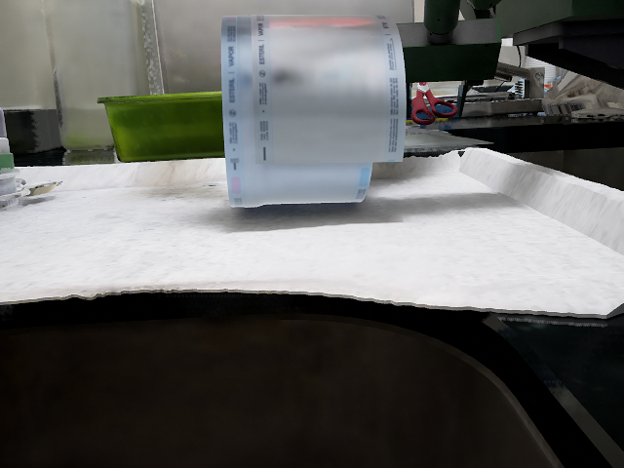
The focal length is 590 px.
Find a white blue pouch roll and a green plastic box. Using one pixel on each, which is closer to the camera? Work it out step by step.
White blue pouch roll: at (317, 143), depth: about 36.9 cm
Green plastic box: at (149, 134), depth: about 64.7 cm
Compare the depths: 36.9 < 64.7
Answer: white blue pouch roll
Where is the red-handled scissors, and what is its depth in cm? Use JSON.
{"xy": [422, 89], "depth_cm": 96.0}
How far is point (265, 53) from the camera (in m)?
0.364
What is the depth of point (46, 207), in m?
0.507
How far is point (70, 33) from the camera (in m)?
0.855
